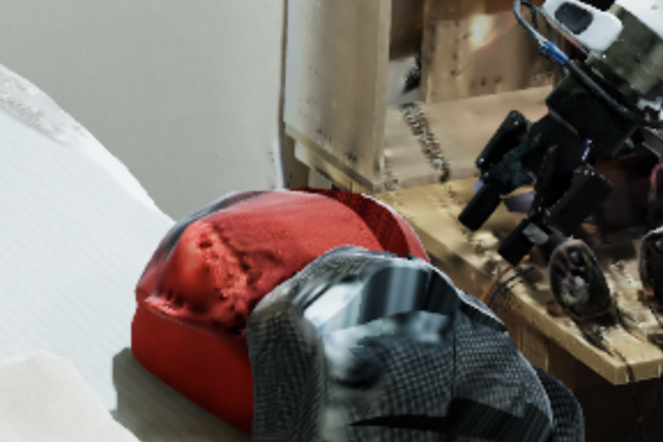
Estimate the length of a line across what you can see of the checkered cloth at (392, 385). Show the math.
Real size ≈ 26.5 cm
Edge pixels: (253, 387), (561, 384)
Size in the image = √((561 - 253)² + (387 - 384)²) = 308 px
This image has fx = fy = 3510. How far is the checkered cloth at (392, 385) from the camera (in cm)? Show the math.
Depth = focal length · real size / size in the image = 3510 · 26.5 / 308 = 302.0 cm
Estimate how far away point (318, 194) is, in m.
3.145
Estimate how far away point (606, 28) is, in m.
2.905
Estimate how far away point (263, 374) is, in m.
2.934
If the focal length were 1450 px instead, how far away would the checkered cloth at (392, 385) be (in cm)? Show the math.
Depth = focal length · real size / size in the image = 1450 · 26.5 / 308 = 124.8 cm
